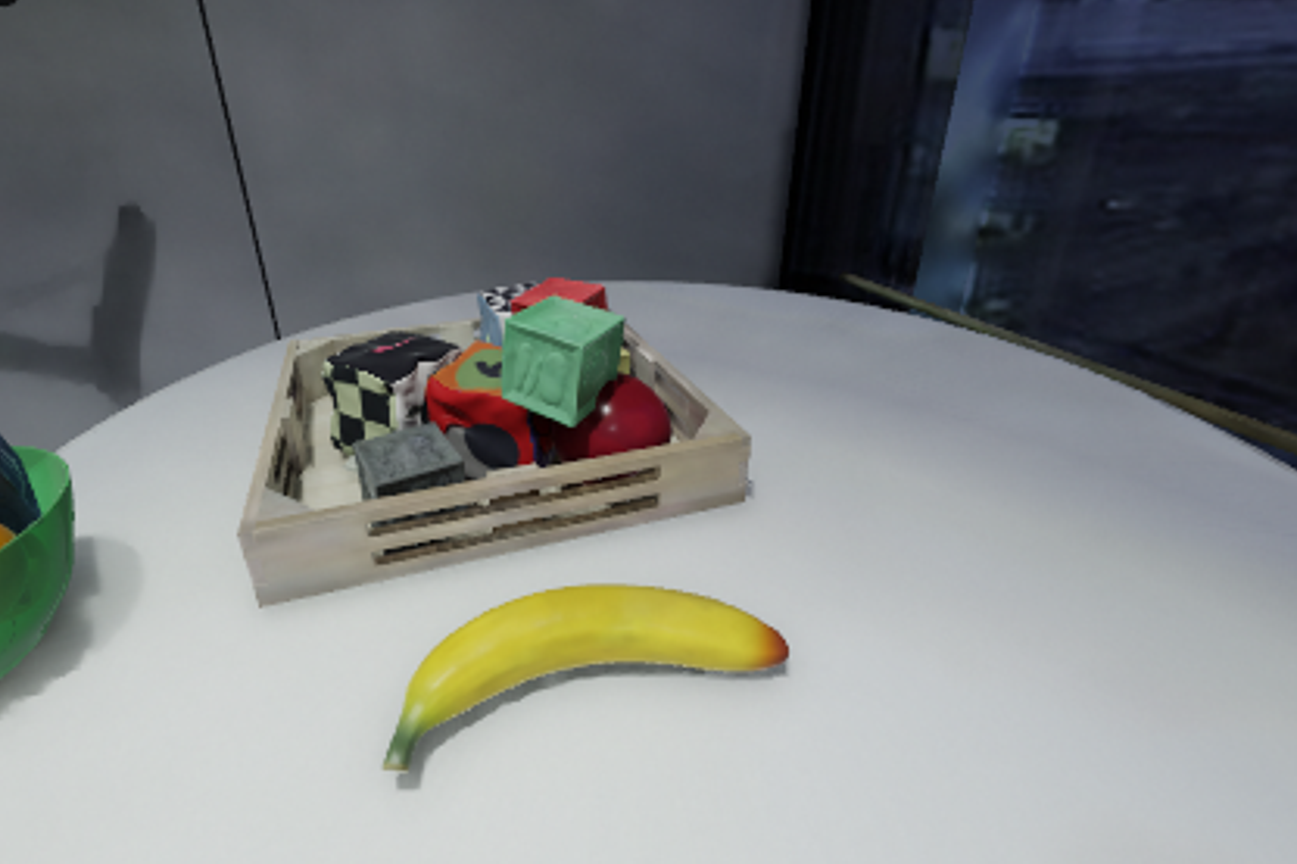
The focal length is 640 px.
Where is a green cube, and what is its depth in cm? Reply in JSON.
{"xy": [565, 354], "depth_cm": 36.0}
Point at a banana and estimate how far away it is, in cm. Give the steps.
Pixel: (515, 653)
Edges: (402, 702), (735, 606)
Span in pixels = √((735 - 402)² + (702 - 606)²) = 347 px
Real span ≈ 15.3 cm
Depth = focal length × real span / span in pixels = 640 × 15.3 / 347 = 28.2 cm
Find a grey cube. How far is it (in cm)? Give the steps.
Pixel: (431, 456)
Edges: (358, 469), (454, 451)
Span in pixels = √((454 - 358)² + (469 - 451)²) = 98 px
Real span ≈ 5.6 cm
Depth = focal length × real span / span in pixels = 640 × 5.6 / 98 = 36.6 cm
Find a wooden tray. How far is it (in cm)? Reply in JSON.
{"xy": [319, 550], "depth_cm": 34.5}
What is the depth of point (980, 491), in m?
0.425
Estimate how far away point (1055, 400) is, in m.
0.533
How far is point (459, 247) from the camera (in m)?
1.108
